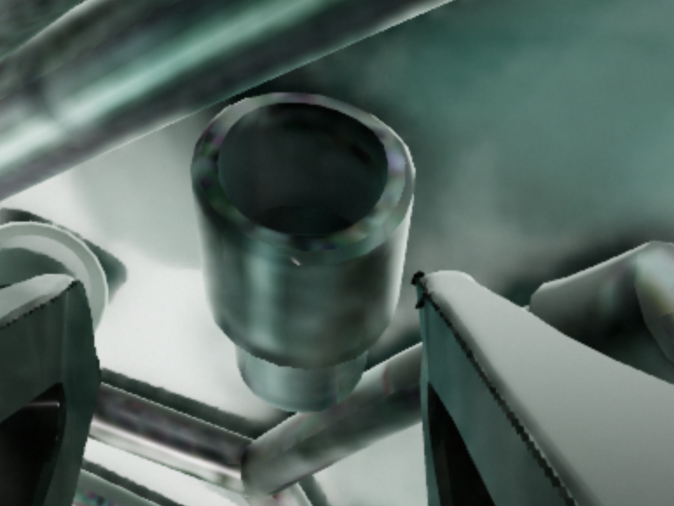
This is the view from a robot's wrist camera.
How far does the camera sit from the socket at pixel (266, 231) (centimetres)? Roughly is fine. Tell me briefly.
That's 10 cm.
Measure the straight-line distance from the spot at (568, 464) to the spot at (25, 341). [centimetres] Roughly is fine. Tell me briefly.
5 cm
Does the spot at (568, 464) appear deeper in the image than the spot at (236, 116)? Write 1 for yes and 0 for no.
0
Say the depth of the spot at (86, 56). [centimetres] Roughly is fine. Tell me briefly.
It's 10 cm away.
